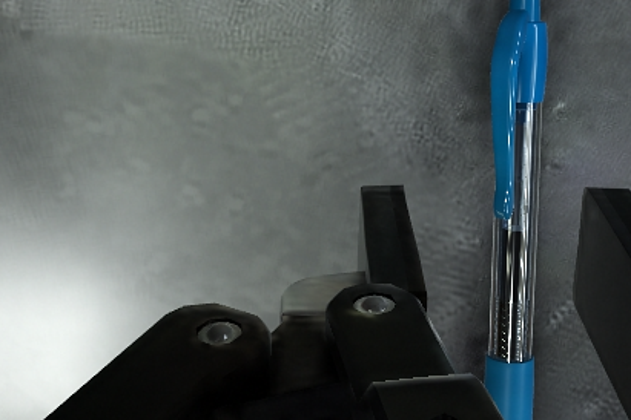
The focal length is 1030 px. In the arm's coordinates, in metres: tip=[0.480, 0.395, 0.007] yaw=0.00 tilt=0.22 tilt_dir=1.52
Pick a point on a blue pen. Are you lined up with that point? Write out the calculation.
Blue pen: pixel (512, 325)
Spot straight below the gripper: (435, 168)
Gap right in the picture ≈ 0.017 m
Gap up in the picture ≈ -0.034 m
Picture right, in the arm's axes = (cos(yaw), sin(yaw)) = (cos(0.00), sin(0.00)) = (1.000, 0.000)
Picture up, in the arm's axes = (-sin(yaw), cos(yaw)) = (0.000, 1.000)
Move = gap right × picture right + gap up × picture up = 0.017 × (1.000, 0.000) + (-0.034) × (0.000, 1.000) = (0.017, -0.034) m
Target = tip + move = (0.480, 0.395) + (0.017, -0.034) = (0.497, 0.361) m
Length of the move = √(0.017² + (-0.034)²) = 0.038 m
Lined up (within 0.02 m)? 0.038 ≥ 0.02, so no
